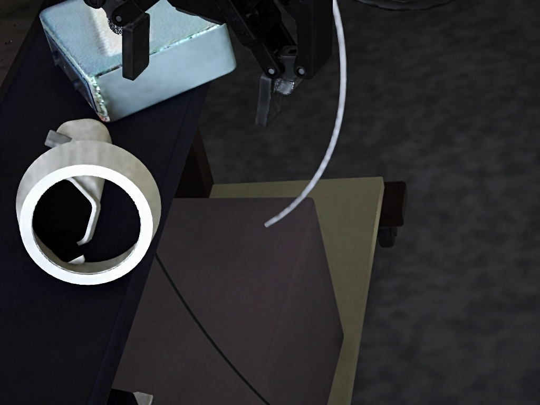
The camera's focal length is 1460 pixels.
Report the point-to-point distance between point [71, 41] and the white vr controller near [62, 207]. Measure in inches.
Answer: about 7.5 inches
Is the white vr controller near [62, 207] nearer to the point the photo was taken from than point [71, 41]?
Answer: yes
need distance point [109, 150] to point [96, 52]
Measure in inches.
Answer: about 7.2 inches
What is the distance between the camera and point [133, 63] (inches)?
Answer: about 34.5 inches
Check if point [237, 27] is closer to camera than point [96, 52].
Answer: yes
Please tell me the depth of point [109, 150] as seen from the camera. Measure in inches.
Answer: about 35.8 inches
